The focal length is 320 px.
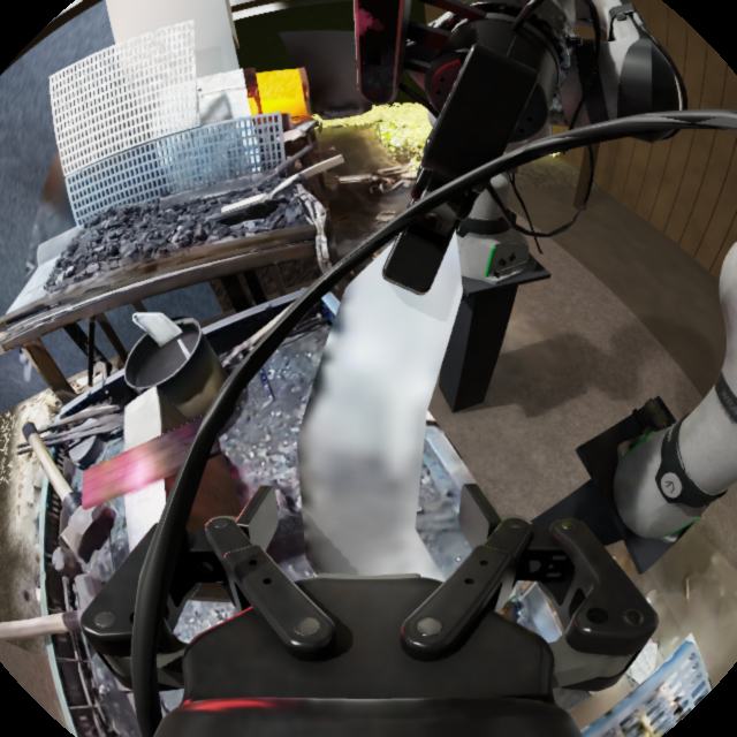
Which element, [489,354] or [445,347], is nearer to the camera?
[445,347]

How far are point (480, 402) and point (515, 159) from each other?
115.7cm

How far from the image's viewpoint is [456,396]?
1.056m

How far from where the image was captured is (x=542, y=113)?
119 millimetres

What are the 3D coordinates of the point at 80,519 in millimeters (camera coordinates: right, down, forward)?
(-637, 334, 458)

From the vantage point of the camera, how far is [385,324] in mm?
138

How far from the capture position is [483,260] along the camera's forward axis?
0.628 m

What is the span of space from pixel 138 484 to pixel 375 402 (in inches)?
14.90

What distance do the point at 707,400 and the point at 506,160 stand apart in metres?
0.367

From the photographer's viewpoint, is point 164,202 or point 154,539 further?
point 164,202

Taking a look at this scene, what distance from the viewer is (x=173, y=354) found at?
2.055ft

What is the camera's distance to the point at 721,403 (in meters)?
0.181

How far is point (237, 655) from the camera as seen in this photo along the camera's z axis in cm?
4.5

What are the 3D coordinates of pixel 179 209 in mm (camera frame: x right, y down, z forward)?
(-665, -560, 909)

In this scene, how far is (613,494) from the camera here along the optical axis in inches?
13.83

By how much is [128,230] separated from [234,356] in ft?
1.741

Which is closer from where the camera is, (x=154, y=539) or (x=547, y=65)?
(x=154, y=539)
